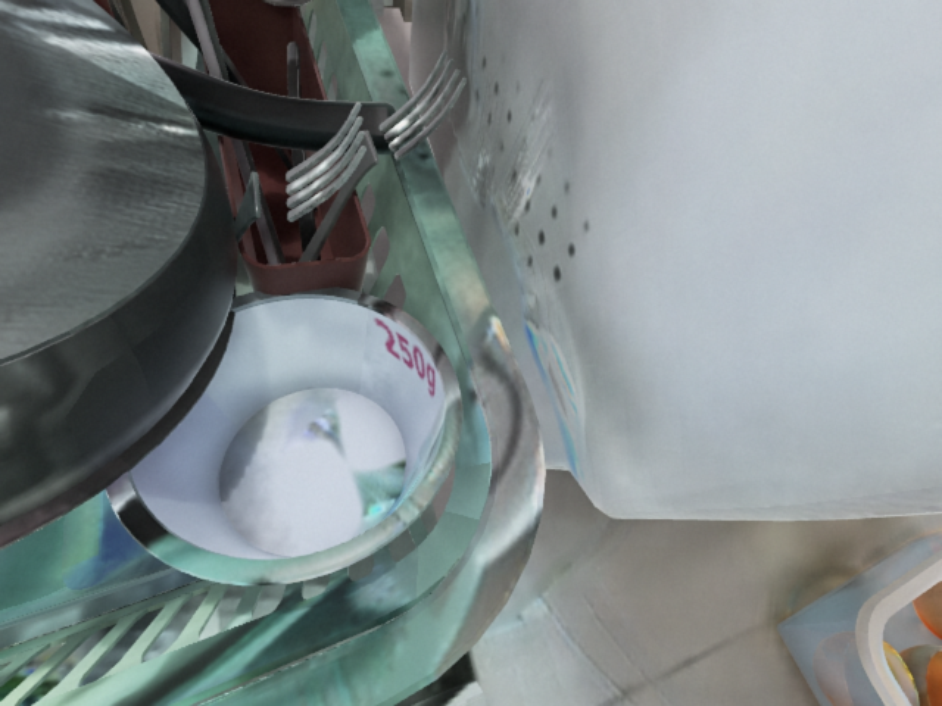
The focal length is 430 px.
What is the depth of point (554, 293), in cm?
17.6
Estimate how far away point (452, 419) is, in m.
0.16
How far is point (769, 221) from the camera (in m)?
0.09
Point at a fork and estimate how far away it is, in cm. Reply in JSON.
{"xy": [299, 171], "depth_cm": 15.3}
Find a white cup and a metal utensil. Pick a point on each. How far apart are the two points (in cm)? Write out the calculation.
White cup: at (324, 468), depth ~ 20.1 cm
Metal utensil: at (292, 53), depth ~ 23.6 cm
Difference across the image ~ 22.2 cm
Depth difference = 23.6 - 20.1 = 3.5 cm
Distance = sqrt(difference across the image**2 + depth difference**2) = sqrt(22.2**2 + 3.5**2) = 22.5 cm
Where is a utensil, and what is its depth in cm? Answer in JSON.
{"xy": [208, 46], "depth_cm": 17.8}
